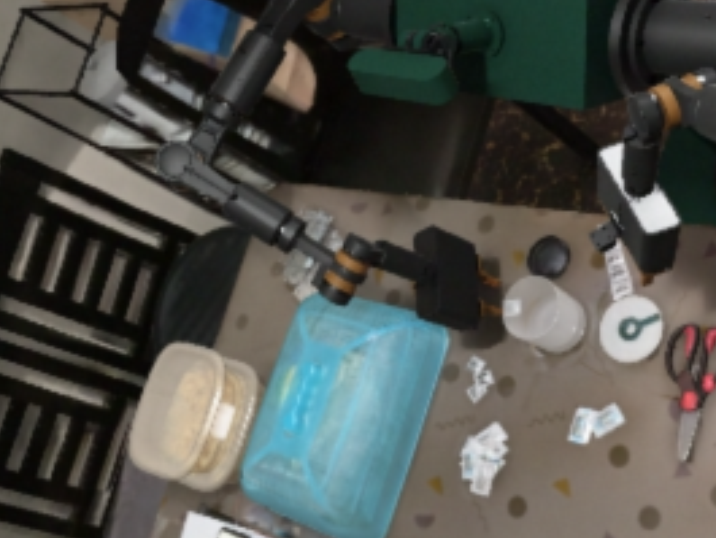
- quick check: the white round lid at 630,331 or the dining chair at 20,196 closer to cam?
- The white round lid.
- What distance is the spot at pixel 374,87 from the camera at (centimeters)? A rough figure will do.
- About 150 cm.
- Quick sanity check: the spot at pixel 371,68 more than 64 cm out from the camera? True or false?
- True.
